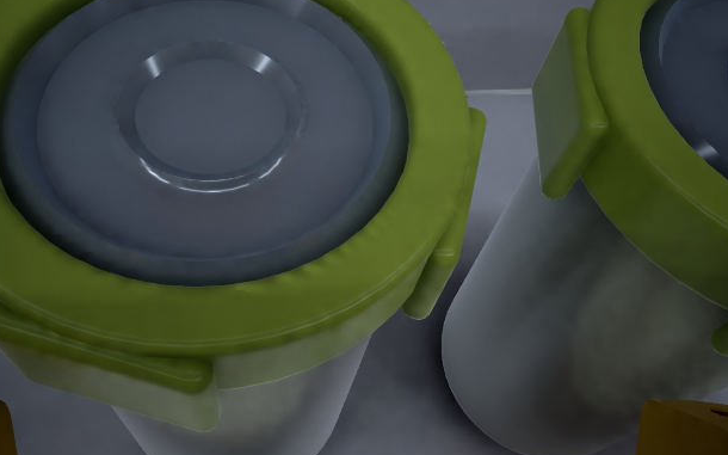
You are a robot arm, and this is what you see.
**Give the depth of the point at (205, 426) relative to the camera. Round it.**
8 centimeters

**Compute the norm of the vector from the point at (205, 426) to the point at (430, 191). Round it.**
4 centimeters

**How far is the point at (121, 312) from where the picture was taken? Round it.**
7 centimeters

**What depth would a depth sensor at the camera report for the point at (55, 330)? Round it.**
7 centimeters

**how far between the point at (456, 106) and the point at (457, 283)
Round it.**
14 centimeters

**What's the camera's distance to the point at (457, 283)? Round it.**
22 centimeters

